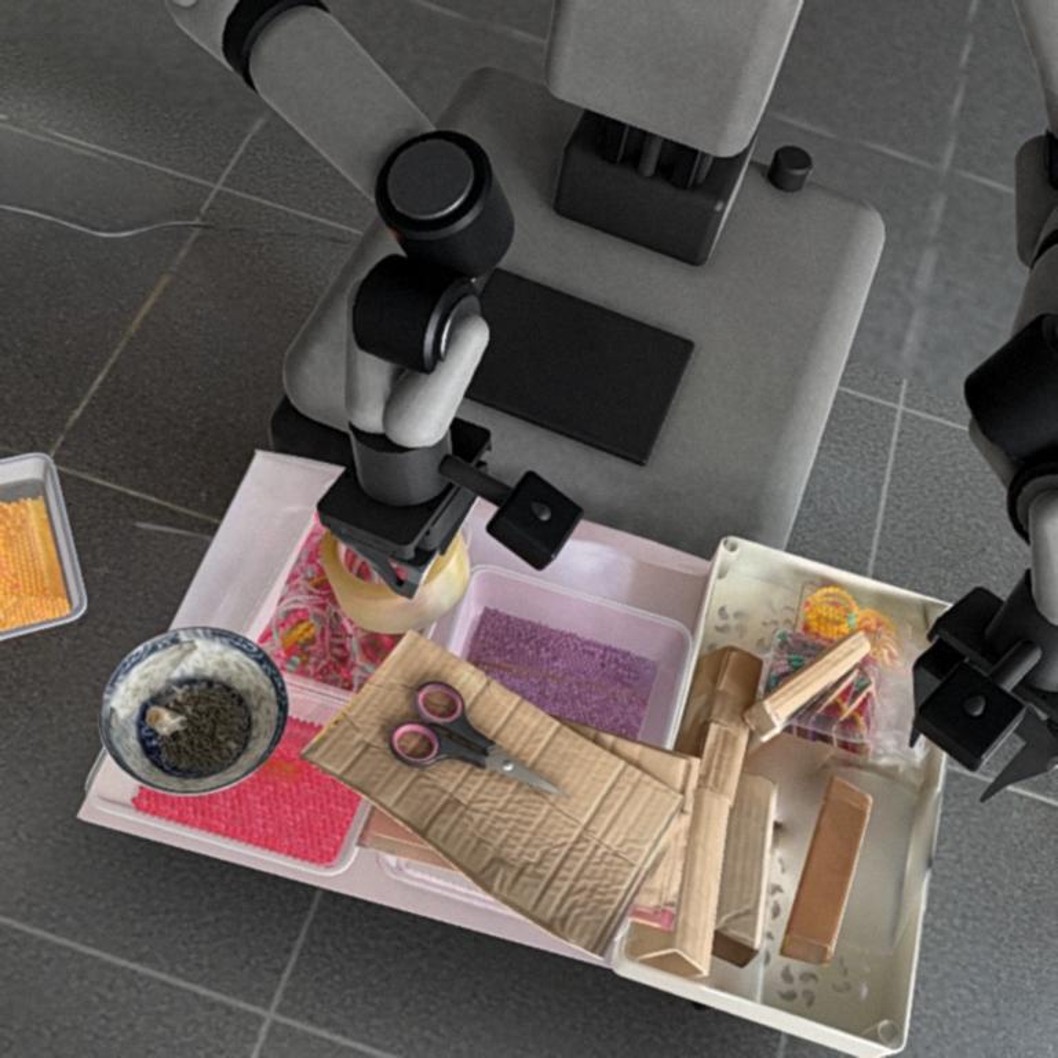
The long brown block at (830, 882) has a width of 3.4 cm.
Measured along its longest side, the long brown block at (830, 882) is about 12.8 cm.
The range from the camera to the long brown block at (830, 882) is 91.3 cm.
